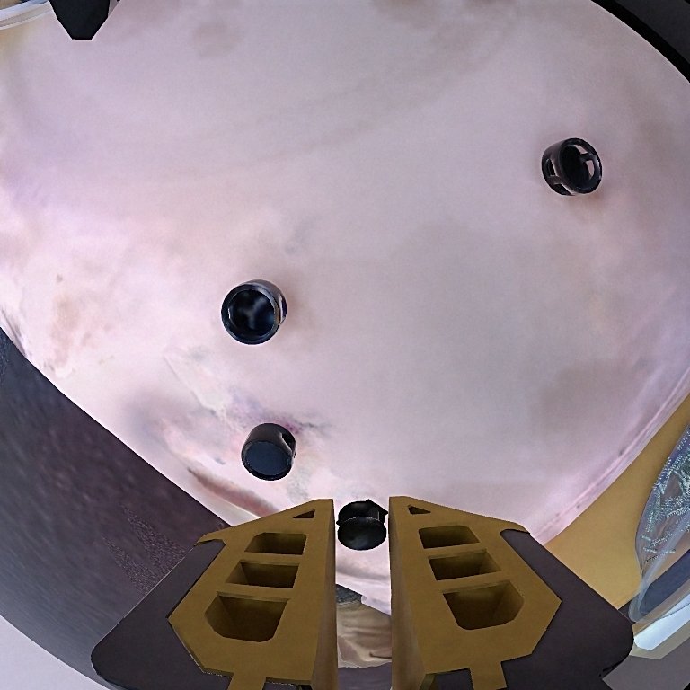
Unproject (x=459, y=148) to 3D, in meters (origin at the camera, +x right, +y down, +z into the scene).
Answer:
(0.031, -0.054, 0.084)

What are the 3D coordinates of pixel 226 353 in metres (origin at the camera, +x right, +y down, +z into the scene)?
(-0.035, 0.003, 0.103)

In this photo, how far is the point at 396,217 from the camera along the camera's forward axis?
0.297 ft

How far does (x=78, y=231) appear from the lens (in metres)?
0.091

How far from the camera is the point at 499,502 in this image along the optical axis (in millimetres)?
119

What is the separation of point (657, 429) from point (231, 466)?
0.586ft

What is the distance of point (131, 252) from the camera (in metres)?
0.094

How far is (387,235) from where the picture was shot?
0.092 meters

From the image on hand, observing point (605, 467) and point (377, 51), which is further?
point (605, 467)

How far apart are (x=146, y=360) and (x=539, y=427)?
0.135 meters

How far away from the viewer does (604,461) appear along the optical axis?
0.374 ft

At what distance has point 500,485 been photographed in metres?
0.117

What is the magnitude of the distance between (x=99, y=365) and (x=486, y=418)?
13.4 centimetres

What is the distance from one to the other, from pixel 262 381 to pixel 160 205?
6.2cm

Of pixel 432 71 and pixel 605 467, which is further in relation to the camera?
pixel 605 467

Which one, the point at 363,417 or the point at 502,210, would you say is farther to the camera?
the point at 363,417

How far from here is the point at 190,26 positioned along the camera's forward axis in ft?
0.240
